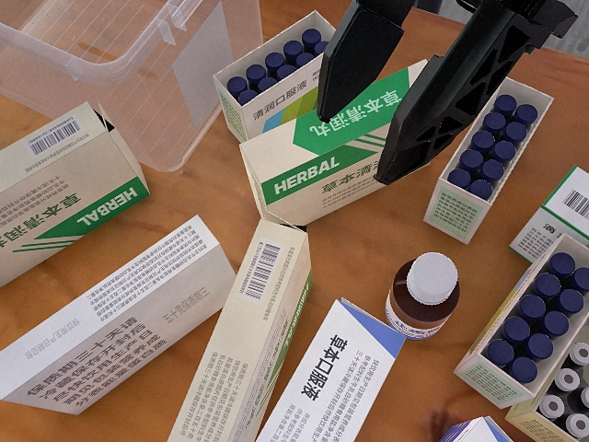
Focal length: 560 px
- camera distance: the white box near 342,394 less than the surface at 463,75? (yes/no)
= No.
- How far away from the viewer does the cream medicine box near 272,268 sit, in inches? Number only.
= 13.3
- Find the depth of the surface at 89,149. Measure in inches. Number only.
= 15.3
